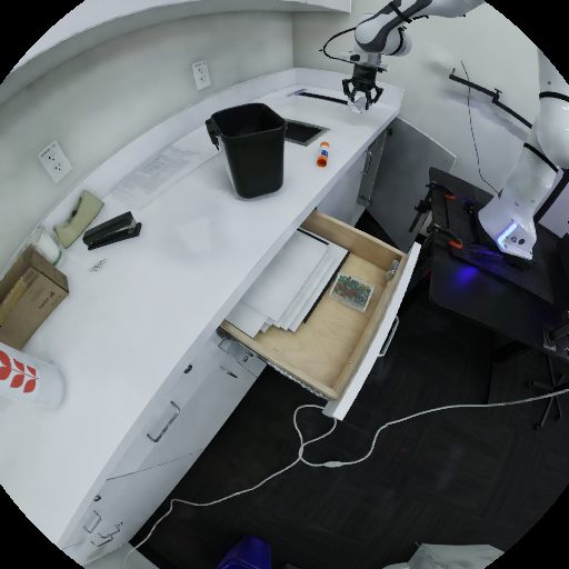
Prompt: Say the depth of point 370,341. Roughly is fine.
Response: 16 inches

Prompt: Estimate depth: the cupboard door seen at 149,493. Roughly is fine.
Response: 21 inches

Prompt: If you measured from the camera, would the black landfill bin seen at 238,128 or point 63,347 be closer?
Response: point 63,347

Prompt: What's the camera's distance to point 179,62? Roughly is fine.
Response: 20 inches

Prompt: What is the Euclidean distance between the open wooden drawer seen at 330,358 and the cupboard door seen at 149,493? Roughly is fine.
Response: 33 inches

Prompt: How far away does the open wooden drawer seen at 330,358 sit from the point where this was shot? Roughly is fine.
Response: 19 inches

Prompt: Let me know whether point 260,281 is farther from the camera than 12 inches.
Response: yes

